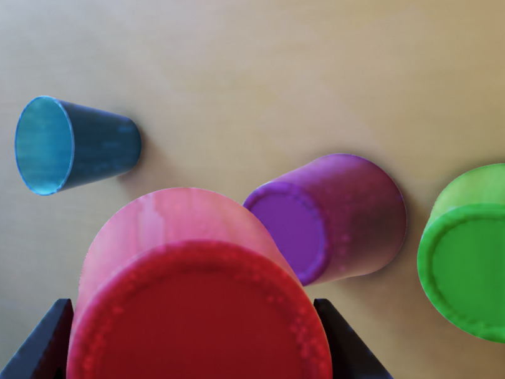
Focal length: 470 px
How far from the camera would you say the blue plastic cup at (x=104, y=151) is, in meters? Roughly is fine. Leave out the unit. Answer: 0.36
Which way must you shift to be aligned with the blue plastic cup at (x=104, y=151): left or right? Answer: left
